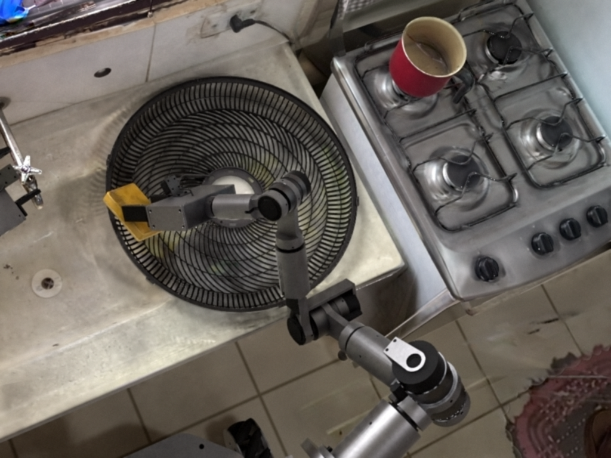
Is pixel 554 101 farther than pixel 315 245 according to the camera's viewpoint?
Yes

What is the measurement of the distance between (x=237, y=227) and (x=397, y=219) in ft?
1.122

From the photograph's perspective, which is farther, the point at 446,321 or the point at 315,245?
the point at 446,321

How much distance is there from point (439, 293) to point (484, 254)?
0.406ft

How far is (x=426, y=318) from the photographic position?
191.0 cm

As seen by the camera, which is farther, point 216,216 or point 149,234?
point 149,234

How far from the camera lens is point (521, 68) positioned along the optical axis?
6.410 feet

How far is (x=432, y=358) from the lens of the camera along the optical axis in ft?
4.238

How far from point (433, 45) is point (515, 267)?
49.2 centimetres

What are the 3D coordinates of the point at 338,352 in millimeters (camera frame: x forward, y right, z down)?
(2625, 99, 368)

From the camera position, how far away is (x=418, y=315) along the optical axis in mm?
1939

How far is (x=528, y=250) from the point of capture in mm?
1801

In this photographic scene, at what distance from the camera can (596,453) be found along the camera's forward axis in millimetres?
2694

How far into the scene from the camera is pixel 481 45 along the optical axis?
1945mm

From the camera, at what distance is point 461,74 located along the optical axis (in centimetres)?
173.7

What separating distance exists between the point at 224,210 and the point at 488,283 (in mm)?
603

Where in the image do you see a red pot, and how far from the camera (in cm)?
(425, 60), 183.9 cm

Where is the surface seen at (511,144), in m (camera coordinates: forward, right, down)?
(1.871, 0.438, -0.181)

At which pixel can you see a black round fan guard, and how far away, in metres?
(261,189), 1.803 metres

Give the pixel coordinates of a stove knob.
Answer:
(483, 269)
